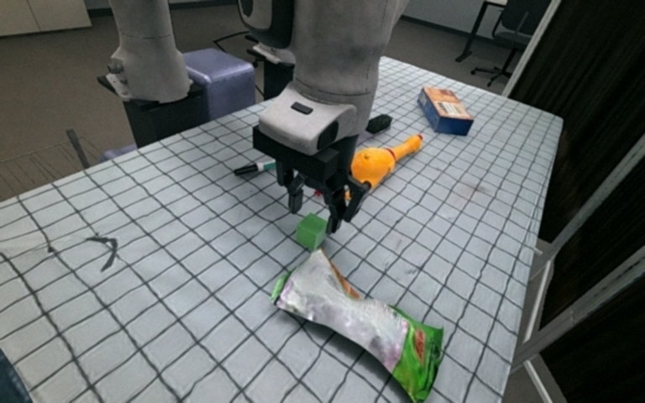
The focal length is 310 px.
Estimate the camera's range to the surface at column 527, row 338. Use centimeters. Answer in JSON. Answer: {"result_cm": 104.1}
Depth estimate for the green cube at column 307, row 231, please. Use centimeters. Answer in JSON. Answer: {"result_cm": 45.5}
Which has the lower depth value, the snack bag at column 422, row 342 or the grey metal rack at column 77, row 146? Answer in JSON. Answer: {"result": "snack bag"}
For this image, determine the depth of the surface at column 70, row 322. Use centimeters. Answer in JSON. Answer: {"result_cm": 35.1}
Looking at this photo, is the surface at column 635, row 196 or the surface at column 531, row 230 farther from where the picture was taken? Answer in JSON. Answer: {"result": "surface at column 635, row 196"}
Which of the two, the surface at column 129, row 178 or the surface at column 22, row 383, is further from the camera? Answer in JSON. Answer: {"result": "surface at column 129, row 178"}
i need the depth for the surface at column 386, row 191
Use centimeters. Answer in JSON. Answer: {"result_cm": 61.1}
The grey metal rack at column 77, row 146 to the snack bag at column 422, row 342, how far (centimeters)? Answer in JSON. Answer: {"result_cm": 101.8}
